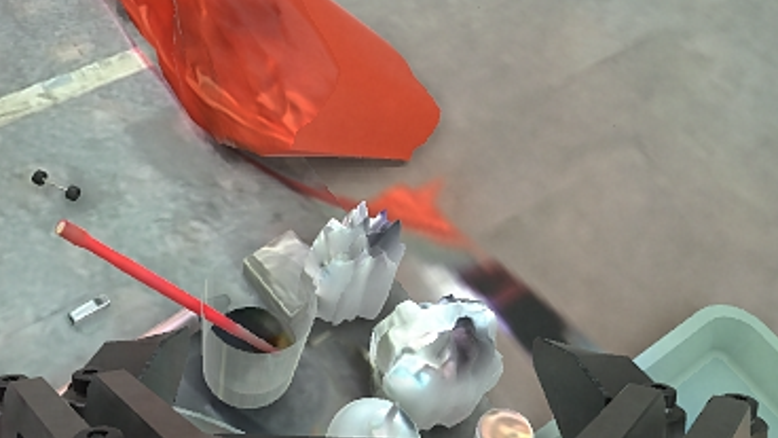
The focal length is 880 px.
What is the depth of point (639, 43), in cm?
69.2
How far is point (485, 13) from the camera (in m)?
0.683
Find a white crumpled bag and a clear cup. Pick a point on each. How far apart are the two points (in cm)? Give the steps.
White crumpled bag: pixel (440, 352), depth ≈ 44.5 cm
Clear cup: pixel (237, 318), depth ≈ 47.7 cm
Gap across the image ≈ 10.7 cm
Depth gap = 47.7 - 44.5 = 3.2 cm
Total distance = √(gap across the image² + depth gap²) = √(10.7² + 3.2²) = 11.2 cm
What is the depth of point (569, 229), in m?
0.574
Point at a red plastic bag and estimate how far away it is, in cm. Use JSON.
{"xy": [318, 92], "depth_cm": 54.6}
